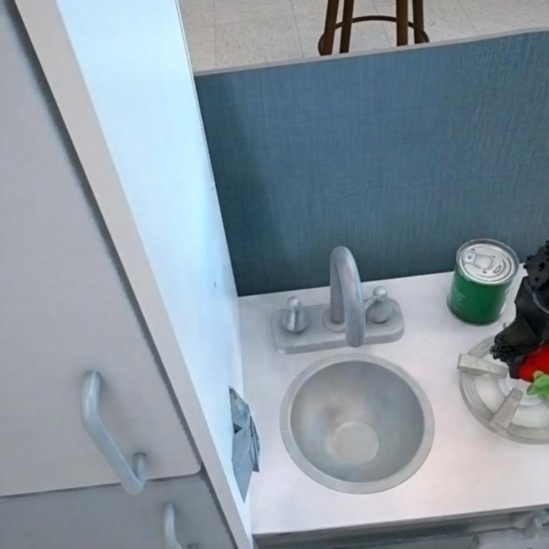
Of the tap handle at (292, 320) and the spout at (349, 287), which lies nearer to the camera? The spout.
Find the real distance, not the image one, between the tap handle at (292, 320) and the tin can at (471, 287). ~20.2 centimeters.
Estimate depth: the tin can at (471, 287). ~67.4 centimeters.
